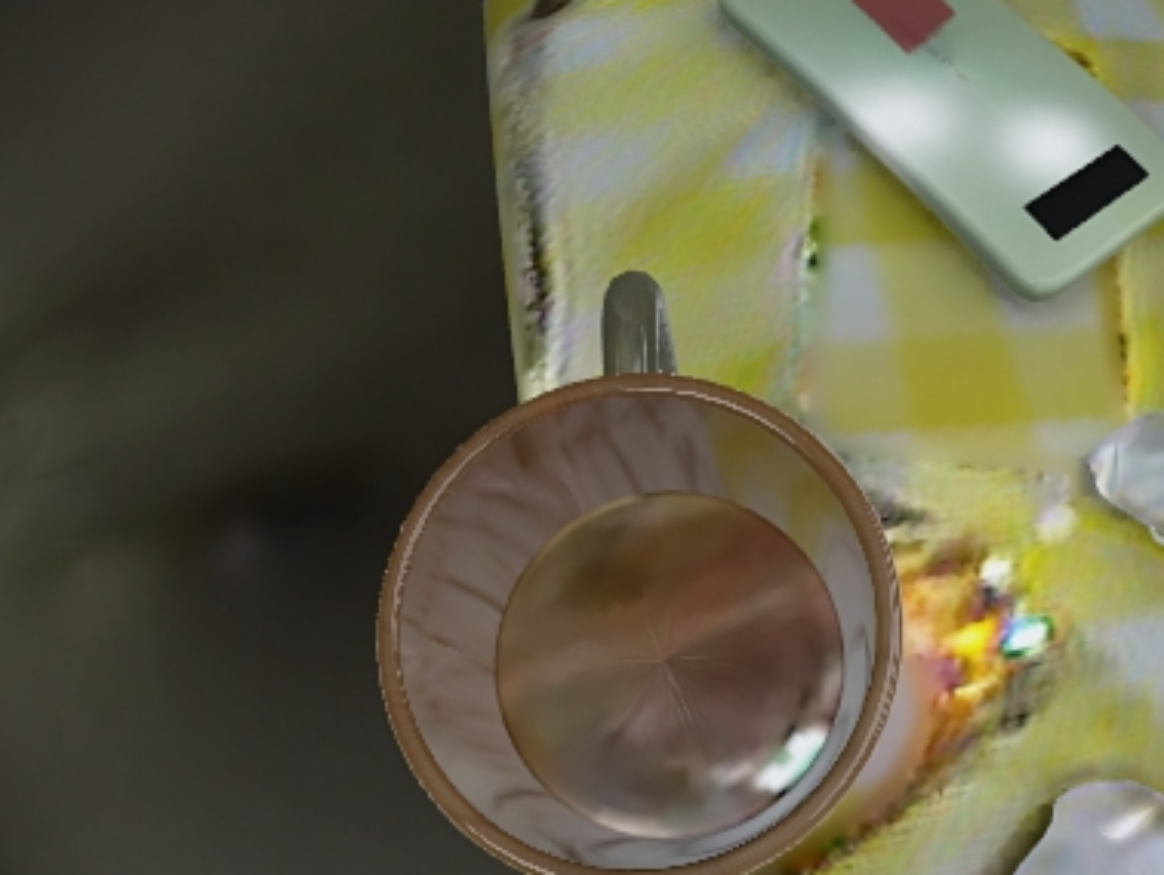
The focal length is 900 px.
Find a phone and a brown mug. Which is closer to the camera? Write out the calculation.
Phone: at (1017, 174), depth ≈ 23.6 cm
Brown mug: at (712, 617), depth ≈ 17.0 cm
Compare the depths: 17.0 < 23.6
Answer: brown mug
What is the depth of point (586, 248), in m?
0.253
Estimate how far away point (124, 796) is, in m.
0.951
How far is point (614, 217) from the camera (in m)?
0.255
